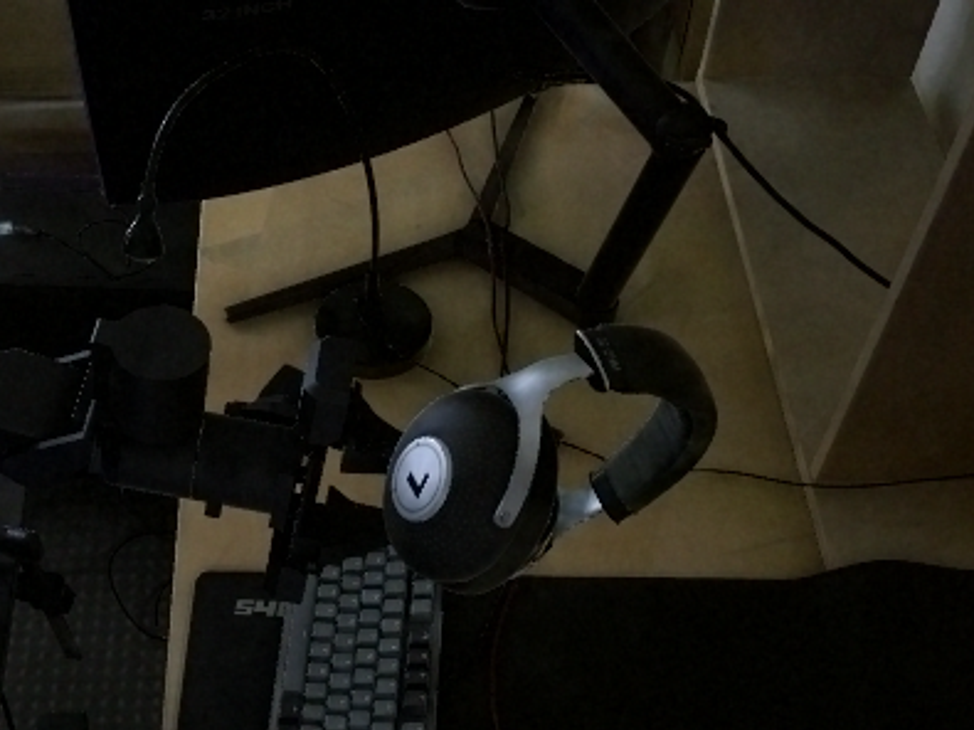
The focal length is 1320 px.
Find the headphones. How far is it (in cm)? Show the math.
Location: (459, 455)
Opposite edges: (387, 534), (702, 371)
Span in the image = √((702 - 387)² + (534 - 371)²) = 355 px
True span ≈ 19.4 cm
Depth = focal length × true span / span in the image = 1320 × 19.4 / 355 = 72.1 cm
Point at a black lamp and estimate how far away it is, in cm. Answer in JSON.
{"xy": [413, 324], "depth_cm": 132.3}
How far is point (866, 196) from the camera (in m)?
1.442
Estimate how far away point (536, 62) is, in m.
1.318
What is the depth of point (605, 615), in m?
1.143
